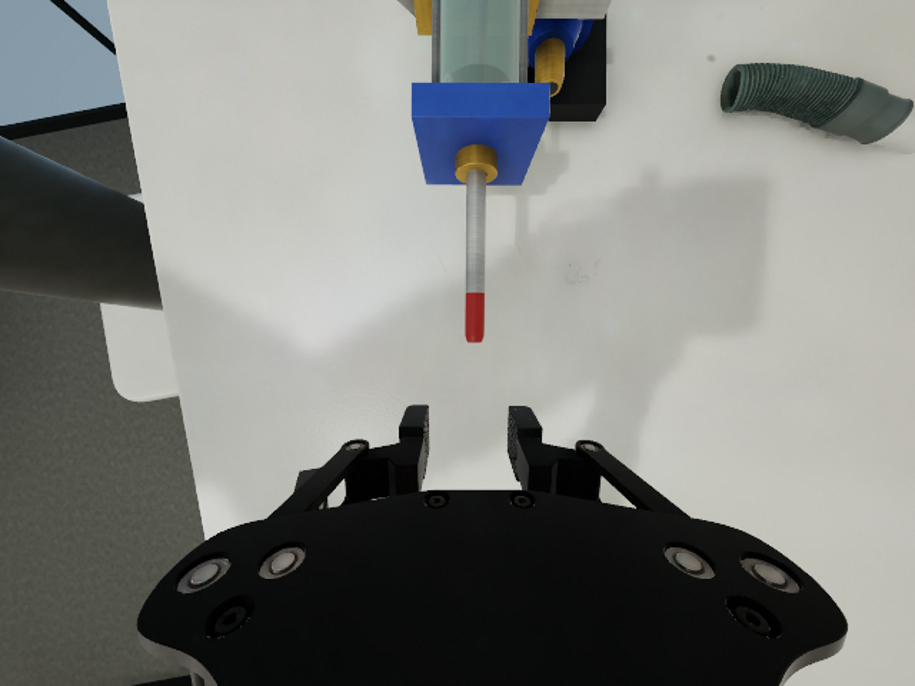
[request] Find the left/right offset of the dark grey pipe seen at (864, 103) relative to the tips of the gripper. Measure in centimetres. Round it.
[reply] right 25
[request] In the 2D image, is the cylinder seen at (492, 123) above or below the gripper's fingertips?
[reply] above
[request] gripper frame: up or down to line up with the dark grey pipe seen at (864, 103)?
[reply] up
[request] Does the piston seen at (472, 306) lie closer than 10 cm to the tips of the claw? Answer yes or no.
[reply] yes
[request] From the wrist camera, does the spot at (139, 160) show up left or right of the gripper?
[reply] left
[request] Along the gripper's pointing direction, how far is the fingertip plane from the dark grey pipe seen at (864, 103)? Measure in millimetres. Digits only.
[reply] 118
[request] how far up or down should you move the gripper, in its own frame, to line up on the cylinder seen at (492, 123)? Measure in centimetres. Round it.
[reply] up 11
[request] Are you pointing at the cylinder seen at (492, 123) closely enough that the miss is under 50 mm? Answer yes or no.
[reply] no
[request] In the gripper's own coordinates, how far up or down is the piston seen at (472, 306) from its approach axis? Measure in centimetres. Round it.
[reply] up 4
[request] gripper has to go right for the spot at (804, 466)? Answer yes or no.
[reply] yes
